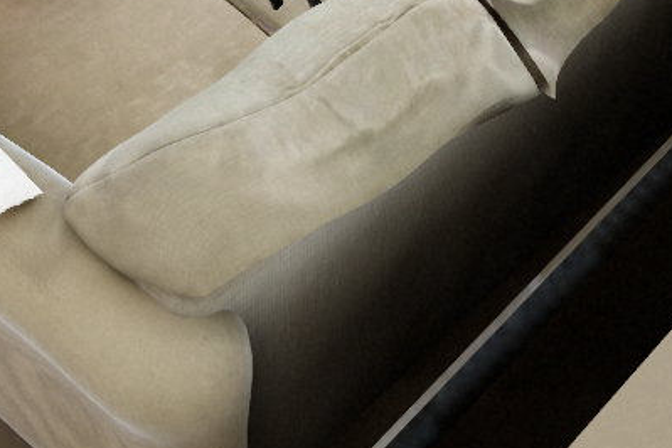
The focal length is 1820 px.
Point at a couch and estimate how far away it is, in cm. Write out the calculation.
Pixel: (430, 74)
Edge pixels: (99, 257), (487, 11)
Apparent span = sqrt((487 - 99)^2 + (257 - 11)^2) = 459 px
Real span ≈ 66.1 cm
Depth = focal length * real span / apparent span = 1820 * 66.1 / 459 = 262.1 cm
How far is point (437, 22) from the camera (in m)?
2.570
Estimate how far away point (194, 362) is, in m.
2.375
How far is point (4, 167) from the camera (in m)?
2.568
